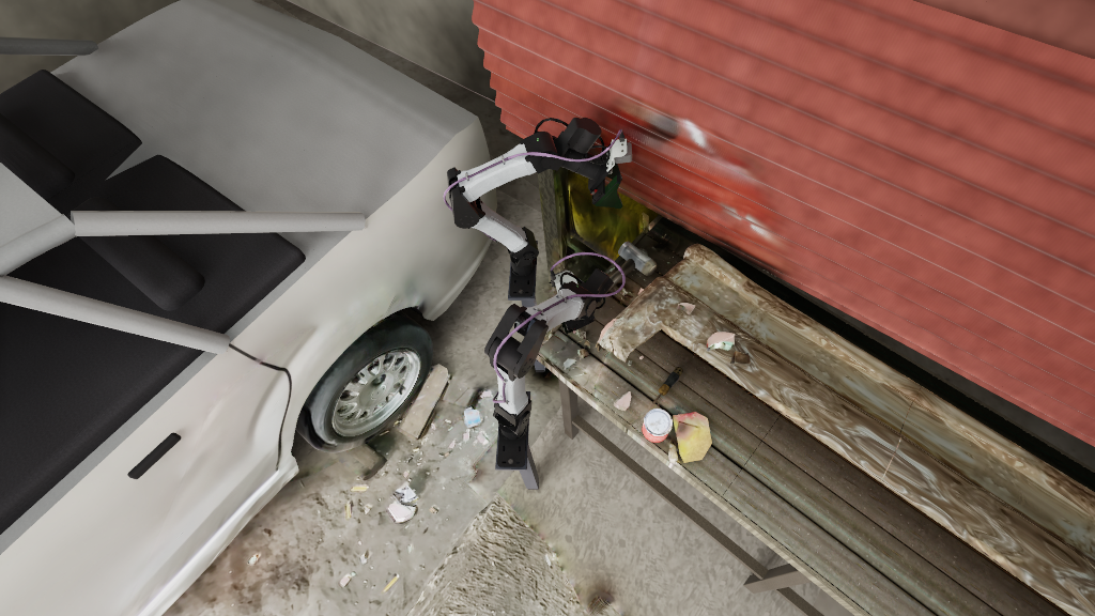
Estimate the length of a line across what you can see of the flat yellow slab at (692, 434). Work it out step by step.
Physical size: about 12.3 cm
Endpoints: (689, 412), (697, 460)
Size in the image = sqrt((697 - 689)^2 + (460 - 412)^2) = 49 px
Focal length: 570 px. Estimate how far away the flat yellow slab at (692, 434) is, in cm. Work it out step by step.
Depth = focal length * physical size / size in the image = 570 * 12.3 / 49 = 143.1 cm
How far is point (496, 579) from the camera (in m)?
1.932
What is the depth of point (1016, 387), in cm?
130.4
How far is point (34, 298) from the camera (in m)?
1.193
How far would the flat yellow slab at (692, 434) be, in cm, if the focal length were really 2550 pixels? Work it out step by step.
Depth = focal length * physical size / size in the image = 2550 * 12.3 / 49 = 640.1 cm
